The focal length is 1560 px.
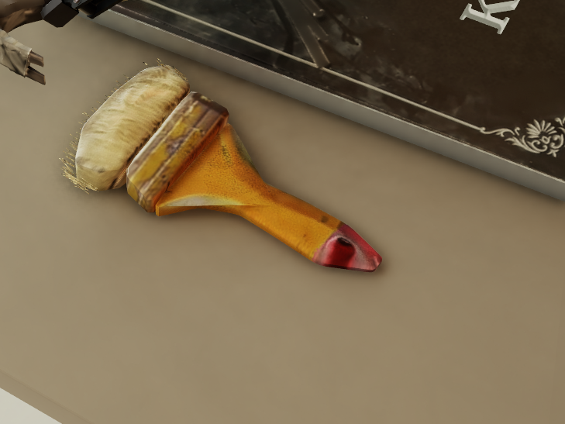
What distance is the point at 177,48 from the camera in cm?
112.4

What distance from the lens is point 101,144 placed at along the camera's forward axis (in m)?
1.045

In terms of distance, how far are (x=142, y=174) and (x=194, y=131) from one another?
0.173 feet

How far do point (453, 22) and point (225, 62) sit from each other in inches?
6.63

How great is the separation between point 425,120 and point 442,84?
36 mm

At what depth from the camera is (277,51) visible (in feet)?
3.643

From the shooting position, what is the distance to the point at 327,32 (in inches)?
44.27

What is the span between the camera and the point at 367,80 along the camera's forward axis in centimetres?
109.9

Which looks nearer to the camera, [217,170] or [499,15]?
[217,170]

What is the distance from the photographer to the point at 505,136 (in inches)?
42.39

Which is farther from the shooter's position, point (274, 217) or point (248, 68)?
point (248, 68)

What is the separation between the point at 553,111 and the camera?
109.3 cm

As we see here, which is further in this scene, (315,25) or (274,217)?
(315,25)

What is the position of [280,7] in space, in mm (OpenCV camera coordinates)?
(-1, -148, 1136)

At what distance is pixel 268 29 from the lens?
112.3 cm

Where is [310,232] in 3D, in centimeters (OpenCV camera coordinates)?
(1.8, 1.4, 103.3)

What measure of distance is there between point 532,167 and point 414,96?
0.097m
